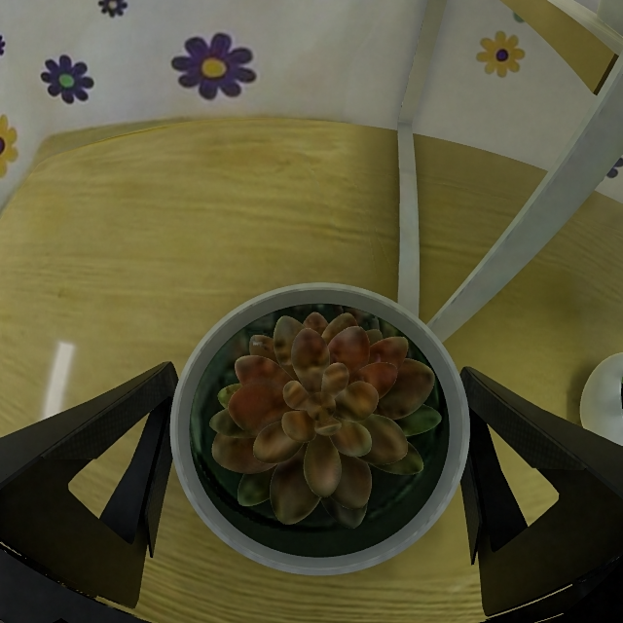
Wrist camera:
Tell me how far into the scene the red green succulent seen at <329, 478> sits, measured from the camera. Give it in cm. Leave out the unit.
7.1
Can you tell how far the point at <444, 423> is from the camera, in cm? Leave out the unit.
10.0
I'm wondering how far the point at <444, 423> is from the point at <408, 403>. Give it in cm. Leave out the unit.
2.6
